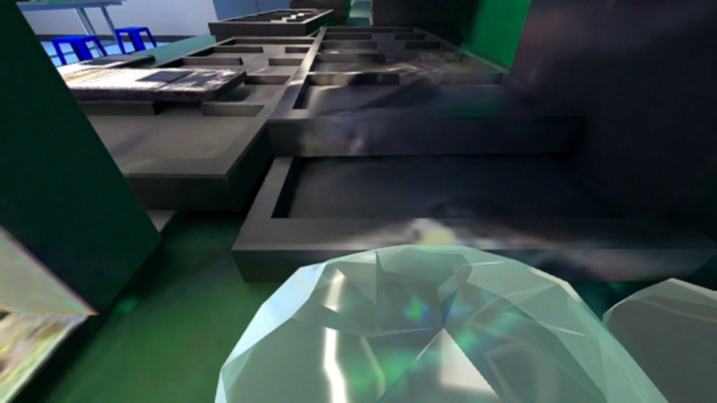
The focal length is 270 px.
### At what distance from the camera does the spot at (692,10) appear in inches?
4.0 inches

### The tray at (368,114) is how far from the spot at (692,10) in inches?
5.2 inches

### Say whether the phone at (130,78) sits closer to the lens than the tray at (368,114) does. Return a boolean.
False

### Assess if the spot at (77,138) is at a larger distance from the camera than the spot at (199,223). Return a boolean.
False

